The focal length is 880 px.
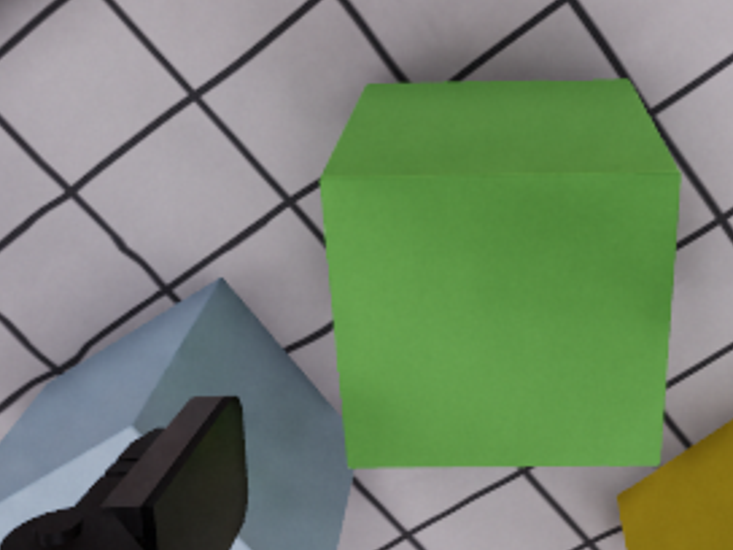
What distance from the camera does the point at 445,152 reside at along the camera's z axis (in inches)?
7.07

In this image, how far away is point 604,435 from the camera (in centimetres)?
19.1

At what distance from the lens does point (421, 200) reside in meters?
0.171

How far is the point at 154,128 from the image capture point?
0.806 ft

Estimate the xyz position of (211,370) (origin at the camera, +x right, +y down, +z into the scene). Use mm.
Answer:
(-38, 24, 239)

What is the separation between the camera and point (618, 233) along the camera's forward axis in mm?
168

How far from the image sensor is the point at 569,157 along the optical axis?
0.172 meters

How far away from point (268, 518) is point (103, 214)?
0.098 meters

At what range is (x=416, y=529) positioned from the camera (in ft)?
0.990

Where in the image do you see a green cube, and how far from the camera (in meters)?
(540,300), 0.178 meters

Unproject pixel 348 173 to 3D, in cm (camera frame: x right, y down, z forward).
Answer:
(-0.2, -2.0, 17.2)

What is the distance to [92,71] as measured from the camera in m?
0.240
